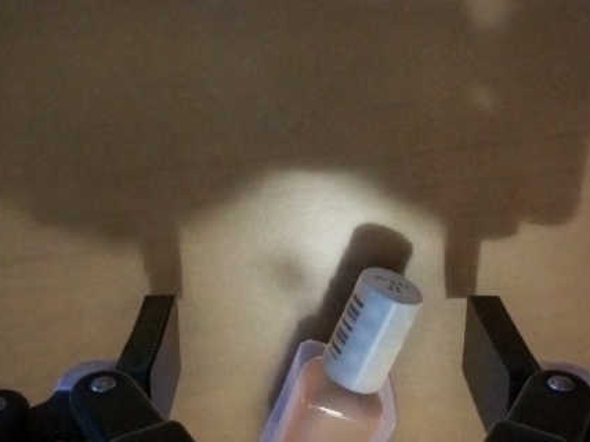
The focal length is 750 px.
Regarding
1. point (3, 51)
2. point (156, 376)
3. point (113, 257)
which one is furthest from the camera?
point (113, 257)

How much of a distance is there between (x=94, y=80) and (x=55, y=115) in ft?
0.044

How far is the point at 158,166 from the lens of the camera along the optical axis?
187 mm

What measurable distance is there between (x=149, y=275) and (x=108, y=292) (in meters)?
0.013

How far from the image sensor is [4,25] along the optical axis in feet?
0.568

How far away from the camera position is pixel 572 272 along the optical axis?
0.199 m

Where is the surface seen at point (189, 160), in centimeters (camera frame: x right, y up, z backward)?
(-2.6, 1.5, -18.6)

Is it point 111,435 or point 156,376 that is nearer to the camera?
point 111,435

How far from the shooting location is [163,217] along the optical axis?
0.631ft

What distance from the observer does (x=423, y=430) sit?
8.66 inches

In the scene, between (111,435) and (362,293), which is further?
(362,293)

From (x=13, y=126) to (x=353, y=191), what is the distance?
8.6 cm

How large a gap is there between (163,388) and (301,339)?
0.055 metres

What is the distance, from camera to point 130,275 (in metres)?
0.199

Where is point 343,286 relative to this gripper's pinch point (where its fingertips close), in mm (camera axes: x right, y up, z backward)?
(7, 7, -9)

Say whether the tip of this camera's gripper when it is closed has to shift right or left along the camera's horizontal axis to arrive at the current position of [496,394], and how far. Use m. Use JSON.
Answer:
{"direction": "right", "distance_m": 0.035}

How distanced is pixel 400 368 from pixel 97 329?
8.5 cm

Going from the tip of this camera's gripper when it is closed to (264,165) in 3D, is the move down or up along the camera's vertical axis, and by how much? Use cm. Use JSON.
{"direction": "up", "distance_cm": 3.8}

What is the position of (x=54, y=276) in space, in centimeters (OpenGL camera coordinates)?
(-6.4, -1.5, -19.9)

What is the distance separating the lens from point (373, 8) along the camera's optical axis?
172 mm

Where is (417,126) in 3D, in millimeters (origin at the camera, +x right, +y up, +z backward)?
(30, 23, -183)

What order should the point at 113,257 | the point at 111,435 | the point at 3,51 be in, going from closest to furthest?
the point at 111,435, the point at 3,51, the point at 113,257

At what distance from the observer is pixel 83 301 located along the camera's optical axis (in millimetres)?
202

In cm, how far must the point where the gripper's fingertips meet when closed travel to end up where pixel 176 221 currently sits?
4.4

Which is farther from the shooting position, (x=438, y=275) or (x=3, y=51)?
(x=438, y=275)

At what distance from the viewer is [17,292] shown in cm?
20.1

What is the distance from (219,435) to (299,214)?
75mm
